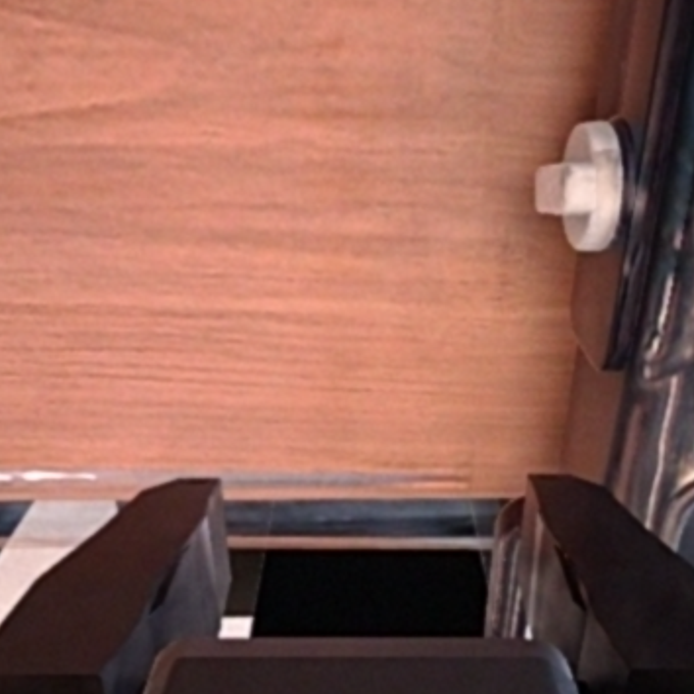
[request] The spot at pixel [148, 496] is how far from the camera? Answer in inches. Round it. Digits only.
[reply] 4
[request] The spot at pixel [649, 444] is how far from the camera? Answer in inches. Round it. Digits only.
[reply] 6
[request] The spot at pixel [691, 461] is how far from the camera? Answer in inches. Round it. Digits only.
[reply] 6
[request] The spot at pixel [691, 85] is how far from the camera? Answer in inches. Round it. Digits only.
[reply] 5
[request] The spot at pixel [604, 251] is how far from the camera? Answer in inches. Round it. Digits only.
[reply] 6
[request] The spot at pixel [26, 559] is how far from the camera? Answer in inches. Round it. Digits only.
[reply] 44
[request] the spot at pixel [655, 361] further than 2 in from cam
(Y/N)
[reply] Y
[request] Estimate the true distance between the spot at pixel [655, 361] and the spot at pixel [691, 461]. Answer in inches. Round it. Digits only.
[reply] 1
